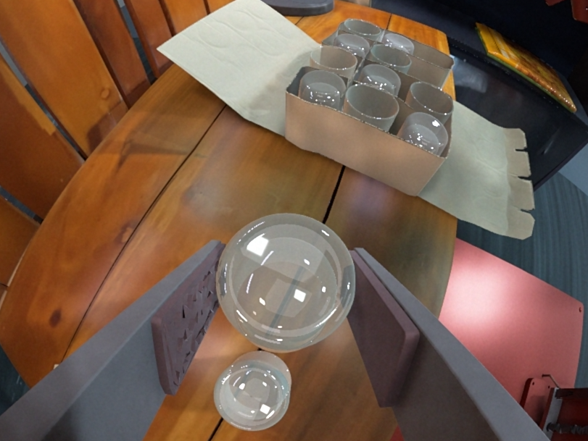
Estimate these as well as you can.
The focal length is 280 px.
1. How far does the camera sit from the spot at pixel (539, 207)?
80.4 centimeters
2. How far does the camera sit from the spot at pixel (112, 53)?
24.1 centimeters
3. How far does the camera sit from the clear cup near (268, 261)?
8.0 centimeters
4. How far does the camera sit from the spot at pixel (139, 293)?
20.7 centimeters
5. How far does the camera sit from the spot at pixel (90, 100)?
24.0 centimeters
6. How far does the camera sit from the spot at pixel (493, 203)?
26.2 centimeters
